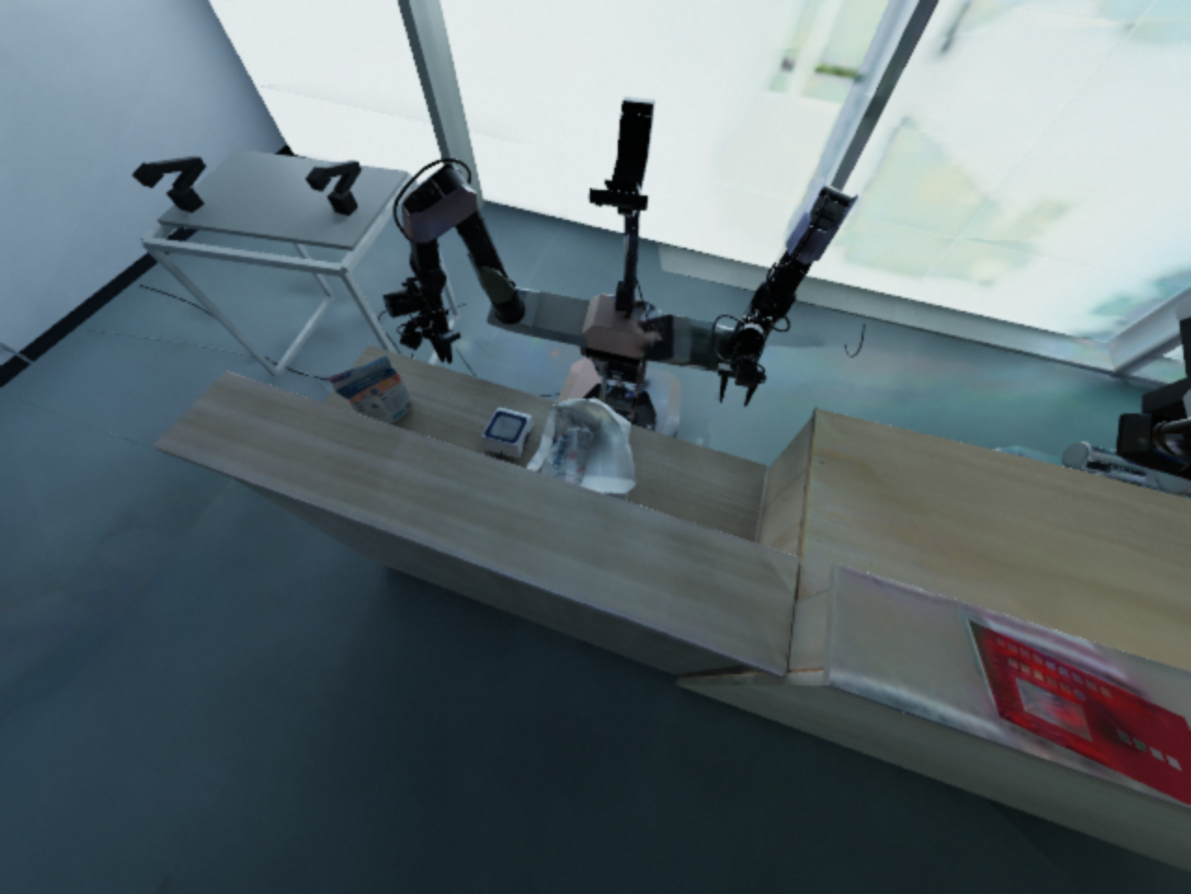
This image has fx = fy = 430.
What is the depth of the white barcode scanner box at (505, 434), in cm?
109.4
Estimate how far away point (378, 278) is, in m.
2.50
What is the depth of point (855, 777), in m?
1.42
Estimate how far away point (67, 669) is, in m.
1.52
